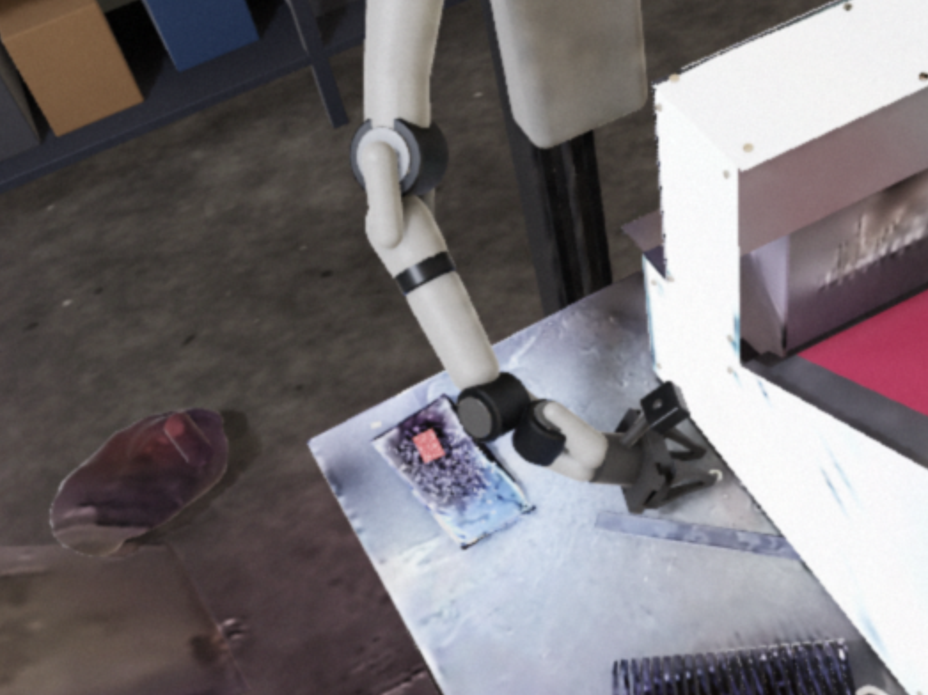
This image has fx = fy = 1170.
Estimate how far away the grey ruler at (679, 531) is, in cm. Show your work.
Real size ≈ 21.6 cm
Edge pixels: (596, 520), (794, 548)
Apparent size = √((794 - 596)² + (548 - 520)²) = 200 px
Distance = focal length · real size / apparent size = 1170 · 21.6 / 200 = 126.4 cm
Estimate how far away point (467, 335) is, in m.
1.225
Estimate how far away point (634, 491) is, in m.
1.255
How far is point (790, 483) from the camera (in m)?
1.166
